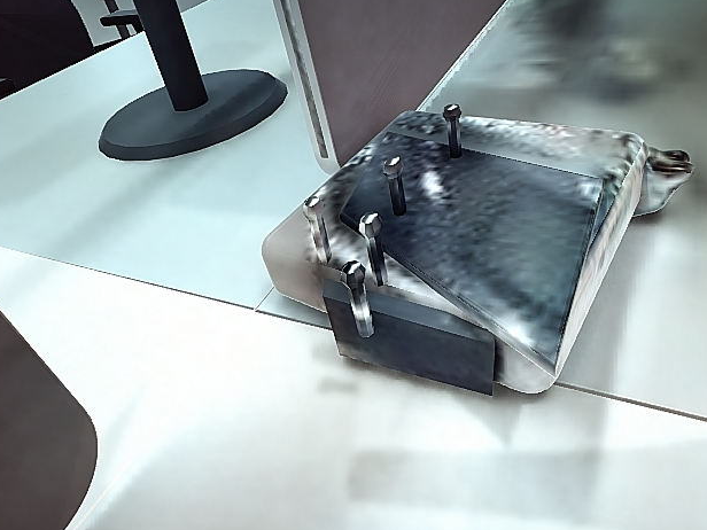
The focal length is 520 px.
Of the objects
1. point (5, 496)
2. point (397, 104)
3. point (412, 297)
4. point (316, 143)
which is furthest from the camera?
point (397, 104)

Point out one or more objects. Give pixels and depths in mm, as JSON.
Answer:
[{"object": "boxy slab", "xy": [511, 277], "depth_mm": 218}]

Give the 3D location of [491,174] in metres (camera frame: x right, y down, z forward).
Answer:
(0.074, -0.048, 0.276)

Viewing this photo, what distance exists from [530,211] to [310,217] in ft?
0.345

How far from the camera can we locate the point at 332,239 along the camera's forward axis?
11.00 inches

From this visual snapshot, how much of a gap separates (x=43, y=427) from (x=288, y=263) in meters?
0.133

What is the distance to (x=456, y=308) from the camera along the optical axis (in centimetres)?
22.8

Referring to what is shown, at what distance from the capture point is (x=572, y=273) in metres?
0.211

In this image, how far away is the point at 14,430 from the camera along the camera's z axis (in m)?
0.186

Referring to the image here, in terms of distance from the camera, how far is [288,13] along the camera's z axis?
0.283 metres

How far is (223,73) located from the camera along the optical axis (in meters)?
0.656

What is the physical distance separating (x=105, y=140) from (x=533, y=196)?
1.563 ft

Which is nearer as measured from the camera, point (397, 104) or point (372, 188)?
point (372, 188)

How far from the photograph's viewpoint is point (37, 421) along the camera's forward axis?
0.631 feet

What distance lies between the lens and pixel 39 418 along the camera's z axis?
0.193 metres

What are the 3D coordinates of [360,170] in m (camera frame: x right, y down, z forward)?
(0.005, -0.060, 0.325)

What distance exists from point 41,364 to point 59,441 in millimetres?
33

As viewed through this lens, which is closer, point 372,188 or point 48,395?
point 48,395
